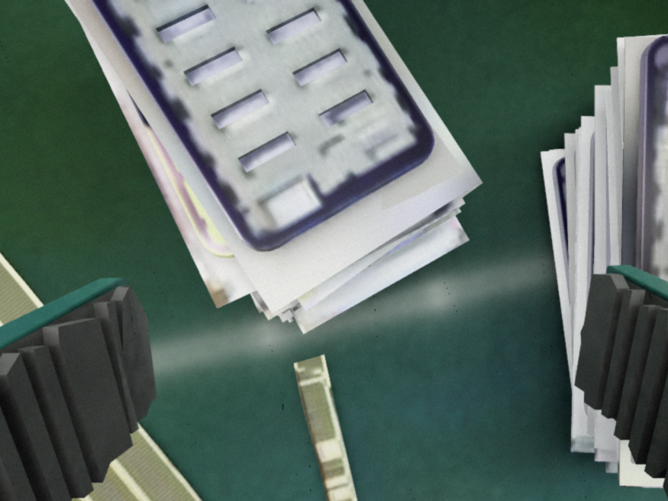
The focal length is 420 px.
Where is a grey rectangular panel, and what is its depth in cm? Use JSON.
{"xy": [275, 83], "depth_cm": 14.3}
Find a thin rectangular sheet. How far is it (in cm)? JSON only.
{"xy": [631, 153], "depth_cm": 17.3}
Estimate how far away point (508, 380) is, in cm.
25.7
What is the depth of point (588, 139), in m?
0.24
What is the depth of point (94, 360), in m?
0.06
